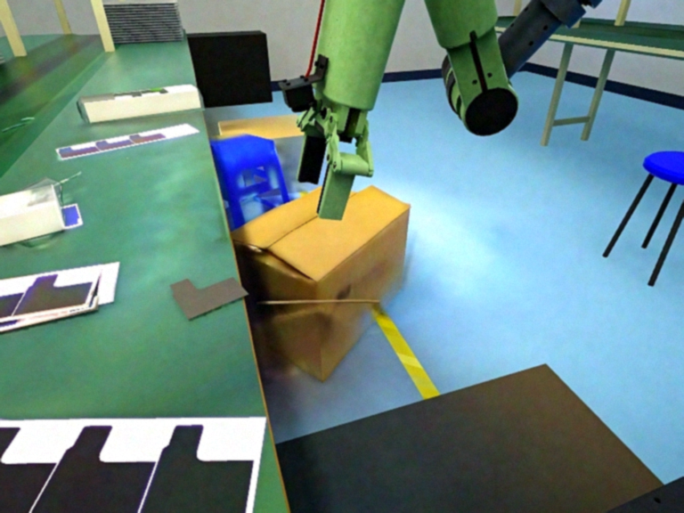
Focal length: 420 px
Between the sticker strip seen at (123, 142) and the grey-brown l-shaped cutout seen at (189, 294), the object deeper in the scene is the sticker strip.
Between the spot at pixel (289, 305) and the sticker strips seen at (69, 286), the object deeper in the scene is the spot at pixel (289, 305).
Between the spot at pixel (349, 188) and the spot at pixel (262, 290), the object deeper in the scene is the spot at pixel (262, 290).
